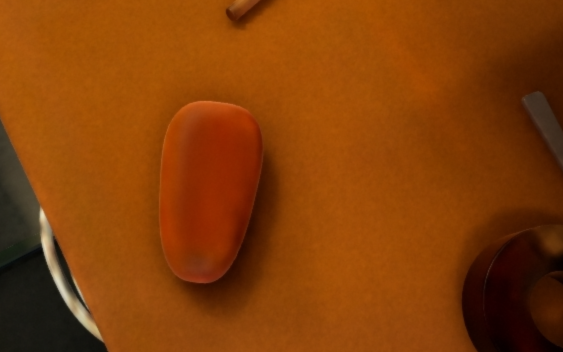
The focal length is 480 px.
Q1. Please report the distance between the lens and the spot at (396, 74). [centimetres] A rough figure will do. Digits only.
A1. 28

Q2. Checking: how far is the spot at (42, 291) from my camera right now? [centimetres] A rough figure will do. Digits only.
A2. 72

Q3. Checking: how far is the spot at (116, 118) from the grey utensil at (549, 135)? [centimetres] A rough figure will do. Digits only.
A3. 22

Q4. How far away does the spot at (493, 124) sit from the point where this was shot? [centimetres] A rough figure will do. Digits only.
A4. 27

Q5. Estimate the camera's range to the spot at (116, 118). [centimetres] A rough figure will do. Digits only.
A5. 25

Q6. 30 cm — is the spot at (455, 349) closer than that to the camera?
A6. yes

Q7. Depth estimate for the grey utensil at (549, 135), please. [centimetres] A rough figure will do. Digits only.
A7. 27

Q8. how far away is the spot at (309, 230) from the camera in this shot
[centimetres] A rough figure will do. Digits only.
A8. 24

